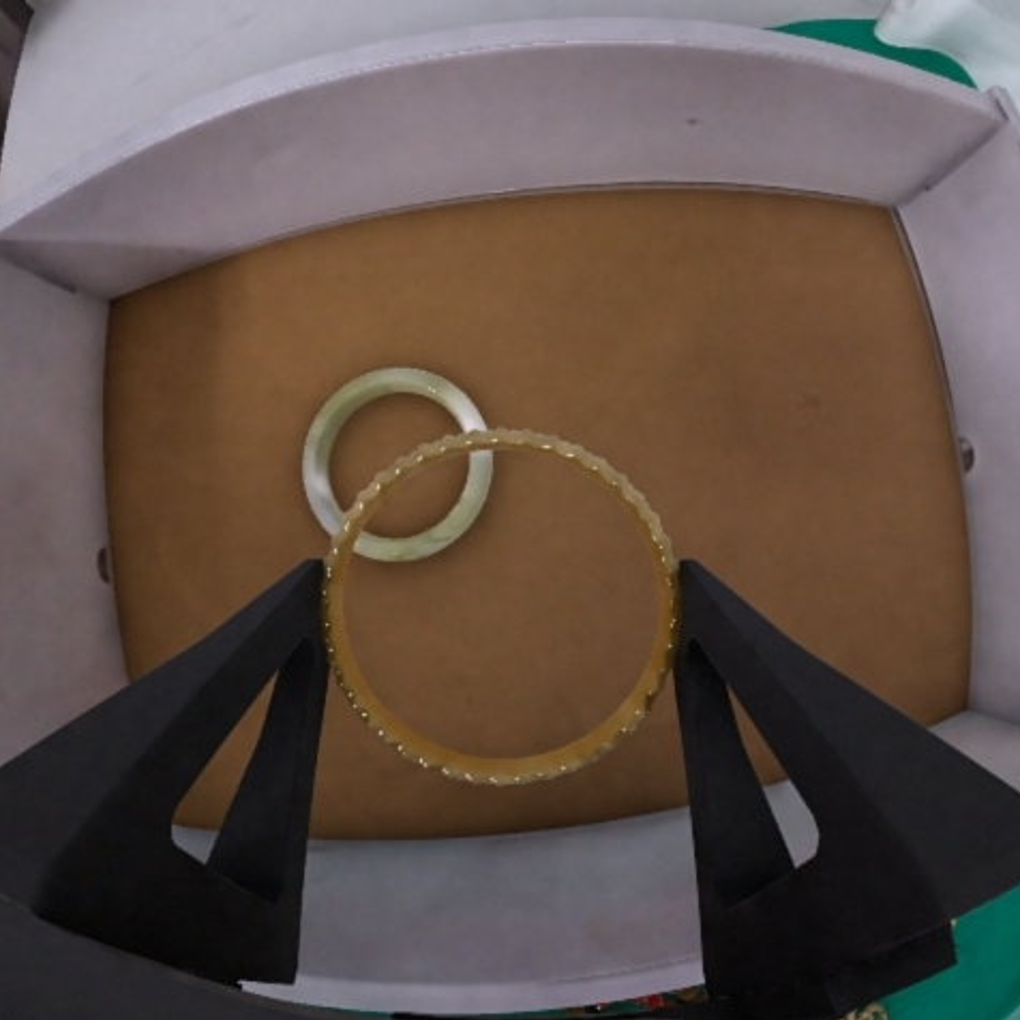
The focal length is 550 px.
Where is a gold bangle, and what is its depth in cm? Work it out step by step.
Position in the image: (669, 603)
Opposite edges: (321, 606), (680, 606)
Span in the image = 680 - 321 = 359 px
Actual span ≈ 6.7 cm
Distance from the camera = focal length × actual span / span in the image = 550 × 6.7 / 359 = 10.3 cm
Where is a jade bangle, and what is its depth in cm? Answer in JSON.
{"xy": [416, 380], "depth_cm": 21.2}
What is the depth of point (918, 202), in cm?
20.5
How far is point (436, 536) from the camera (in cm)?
21.1
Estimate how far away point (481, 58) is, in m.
0.135
